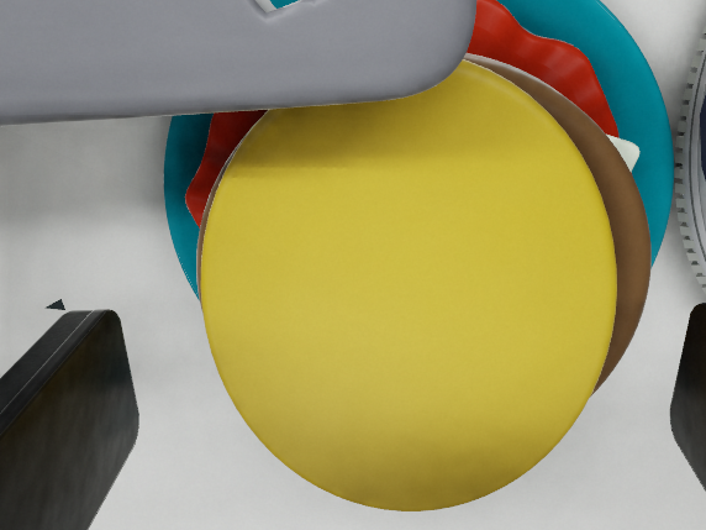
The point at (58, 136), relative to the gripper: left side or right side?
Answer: left
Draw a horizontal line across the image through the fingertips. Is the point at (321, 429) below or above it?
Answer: below
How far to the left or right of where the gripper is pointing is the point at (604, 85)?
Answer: right 3.7 centimetres
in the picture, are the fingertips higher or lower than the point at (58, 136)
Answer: lower
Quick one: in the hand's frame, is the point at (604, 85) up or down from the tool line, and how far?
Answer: up 3.2 centimetres
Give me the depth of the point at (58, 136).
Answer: 12.5 centimetres
